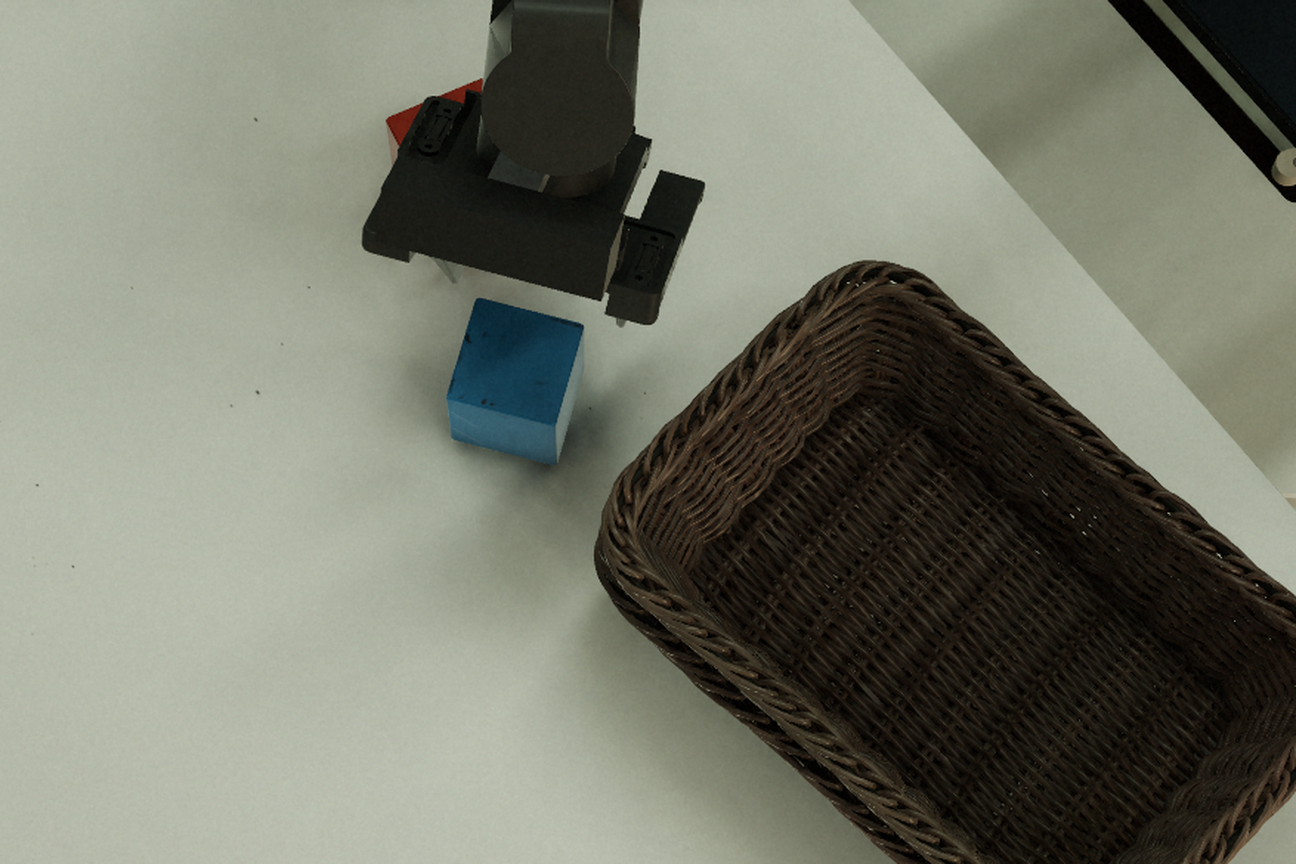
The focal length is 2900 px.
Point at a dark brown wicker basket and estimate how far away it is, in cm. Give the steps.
Location: (659, 579)
Opposite edges: (713, 379), (1245, 844)
Apparent size = sqrt((1245 - 713)**2 + (844 - 379)**2) = 707 px
Real size ~ 30.0 cm
Depth = focal length * real size / apparent size = 2900 * 30.0 / 707 = 123.1 cm
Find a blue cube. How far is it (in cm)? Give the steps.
Location: (517, 402)
Opposite edges: (498, 450), (533, 311)
Apparent size = sqrt((533 - 498)**2 + (450 - 311)**2) = 143 px
Real size ~ 6.8 cm
Depth = focal length * real size / apparent size = 2900 * 6.8 / 143 = 137.9 cm
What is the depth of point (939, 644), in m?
1.266
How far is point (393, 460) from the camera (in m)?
1.320
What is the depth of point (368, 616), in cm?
129.8
